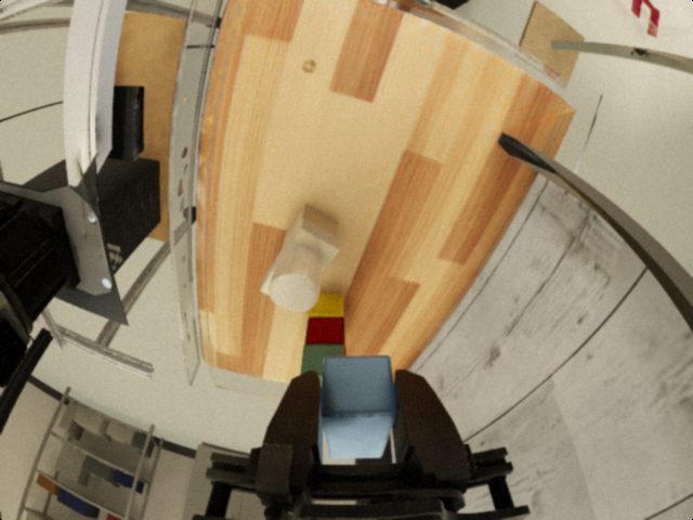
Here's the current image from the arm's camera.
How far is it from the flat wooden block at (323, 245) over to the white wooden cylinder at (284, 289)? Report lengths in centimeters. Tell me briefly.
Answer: 3.7 cm or so.
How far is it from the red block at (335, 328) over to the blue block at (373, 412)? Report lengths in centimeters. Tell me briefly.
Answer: 12.8 cm or so.
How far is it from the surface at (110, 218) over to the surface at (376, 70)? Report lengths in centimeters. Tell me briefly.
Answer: 50.1 cm or so.
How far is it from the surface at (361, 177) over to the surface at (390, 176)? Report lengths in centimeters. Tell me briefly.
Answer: 2.0 cm or so.
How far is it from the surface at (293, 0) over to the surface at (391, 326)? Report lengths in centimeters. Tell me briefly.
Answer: 28.3 cm or so.
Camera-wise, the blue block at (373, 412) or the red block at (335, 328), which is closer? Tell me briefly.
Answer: The blue block sits closer.
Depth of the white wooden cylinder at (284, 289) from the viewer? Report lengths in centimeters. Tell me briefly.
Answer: Looks like 15.8 cm.
